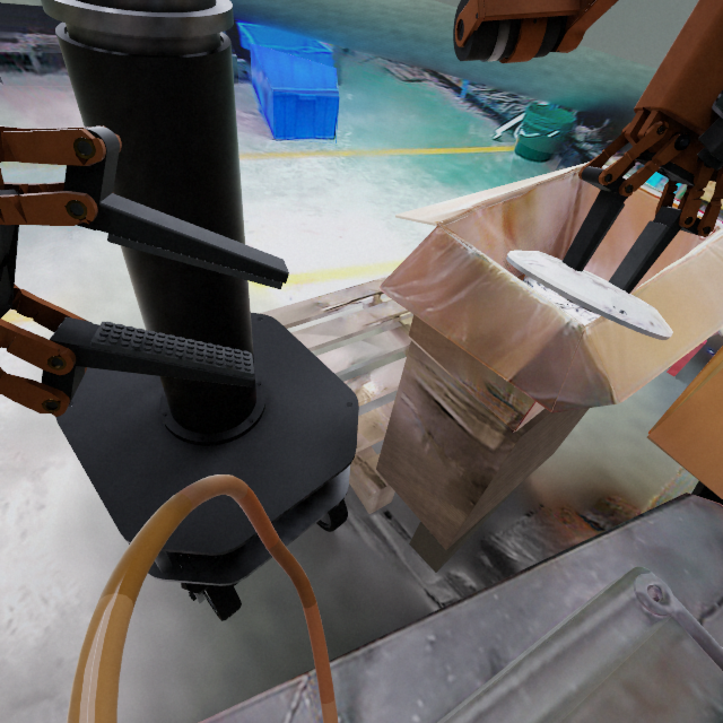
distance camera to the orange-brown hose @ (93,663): 11.3 centimetres
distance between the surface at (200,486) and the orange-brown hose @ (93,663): 9.7 centimetres
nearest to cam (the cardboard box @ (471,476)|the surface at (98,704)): The surface at (98,704)
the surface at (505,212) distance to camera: 73.9 centimetres
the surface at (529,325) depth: 55.0 centimetres
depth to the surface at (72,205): 14.5 centimetres
